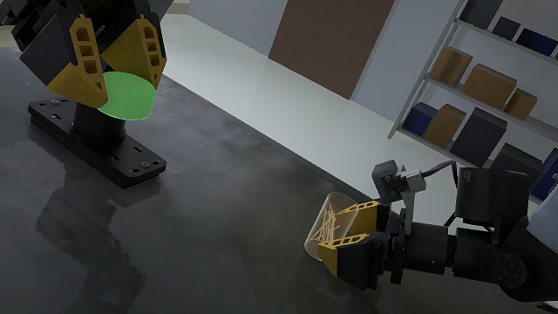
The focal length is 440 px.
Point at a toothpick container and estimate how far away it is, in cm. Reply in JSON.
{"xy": [340, 206], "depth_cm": 56.6}
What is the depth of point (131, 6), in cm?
37.0
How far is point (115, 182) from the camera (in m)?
0.55
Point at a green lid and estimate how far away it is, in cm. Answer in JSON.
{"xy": [138, 104], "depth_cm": 34.4}
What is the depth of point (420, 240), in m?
0.50
